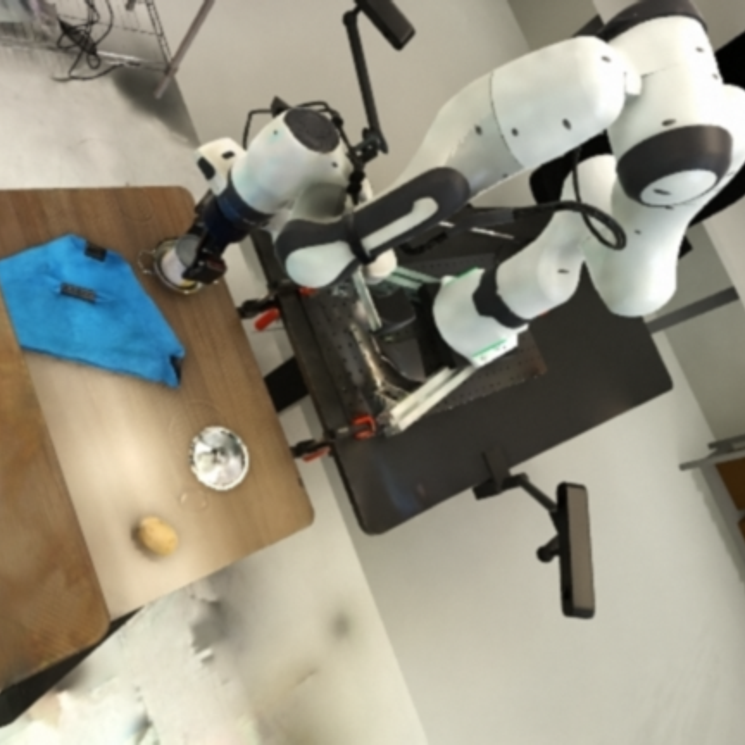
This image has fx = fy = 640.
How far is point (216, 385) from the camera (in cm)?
103.1
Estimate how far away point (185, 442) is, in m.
0.967
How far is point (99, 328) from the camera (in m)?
0.941
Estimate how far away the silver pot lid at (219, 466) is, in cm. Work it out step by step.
Actual size ≈ 9.6 cm
Edge pixels: (219, 427), (219, 489)
Apparent size = 489 - 427 = 62 px
Distance = focal length · actual size / apparent size = 640 · 9.6 / 62 = 99.1 cm
